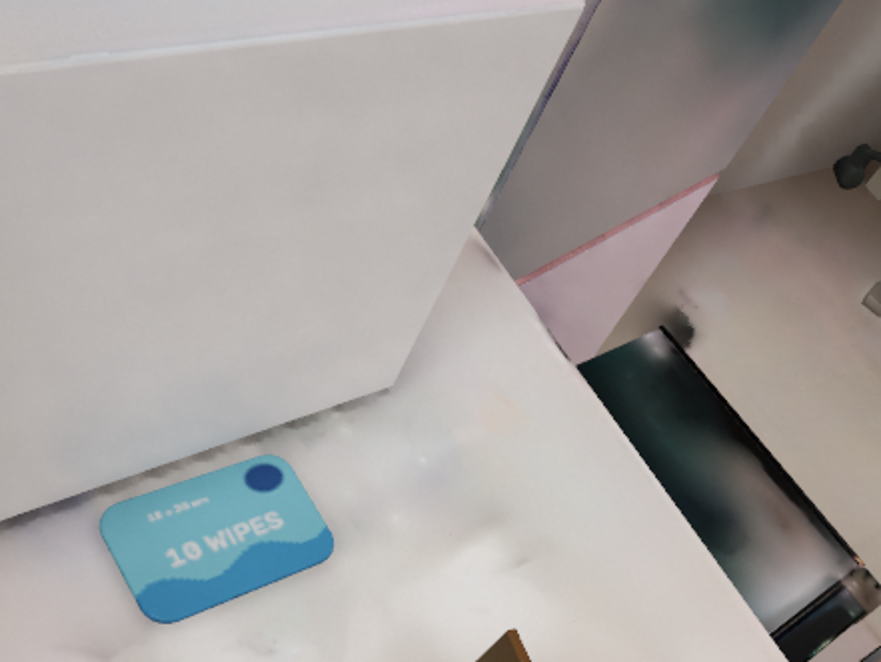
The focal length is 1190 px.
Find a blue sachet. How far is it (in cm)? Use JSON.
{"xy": [154, 533], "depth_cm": 52.7}
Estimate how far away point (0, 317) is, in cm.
38.8
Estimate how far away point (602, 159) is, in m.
0.993
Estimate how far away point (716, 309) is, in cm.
200.8
